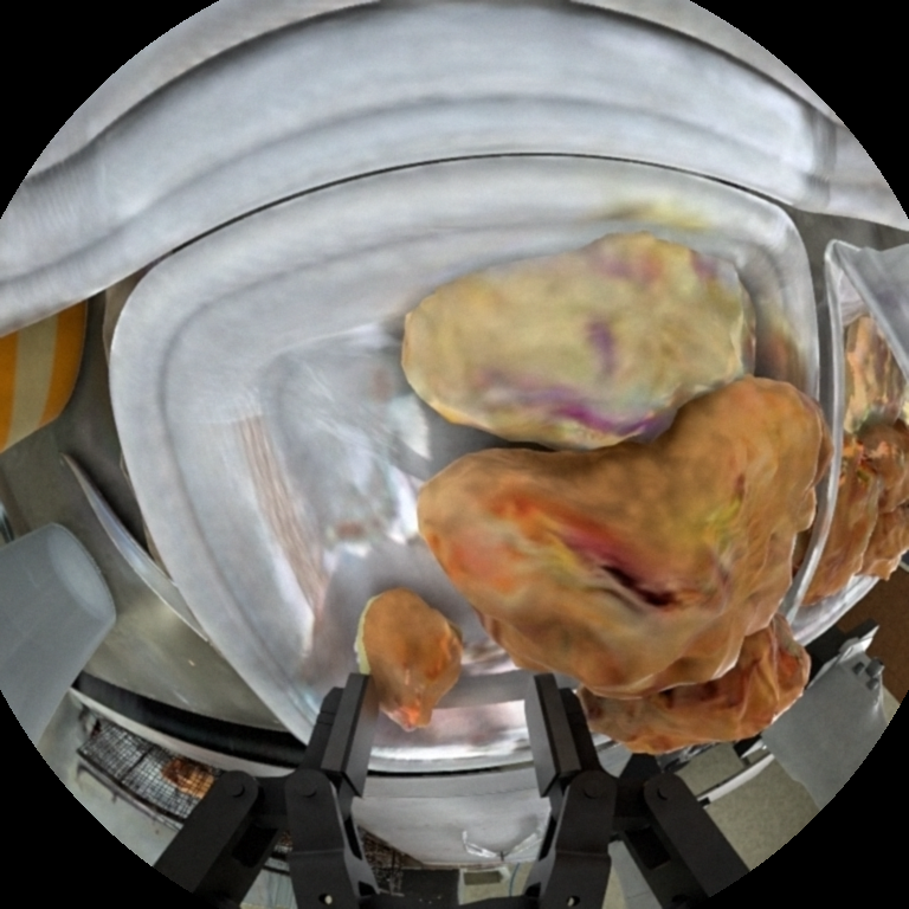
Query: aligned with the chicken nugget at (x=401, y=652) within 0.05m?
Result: yes
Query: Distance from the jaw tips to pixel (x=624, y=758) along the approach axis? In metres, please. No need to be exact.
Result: Approx. 0.05m.
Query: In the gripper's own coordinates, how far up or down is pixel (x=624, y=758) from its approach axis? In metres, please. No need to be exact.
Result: It's 0.21m down.
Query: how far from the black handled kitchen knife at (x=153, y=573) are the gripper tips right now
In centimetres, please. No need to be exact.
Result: It measures 14cm.
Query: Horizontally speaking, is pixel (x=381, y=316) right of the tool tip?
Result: no
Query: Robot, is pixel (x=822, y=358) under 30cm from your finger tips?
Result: yes
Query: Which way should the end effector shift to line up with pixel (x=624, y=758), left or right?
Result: Right.
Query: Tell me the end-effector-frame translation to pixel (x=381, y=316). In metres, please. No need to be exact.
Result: It's 0.02m left, 0.11m up and 0.02m forward.
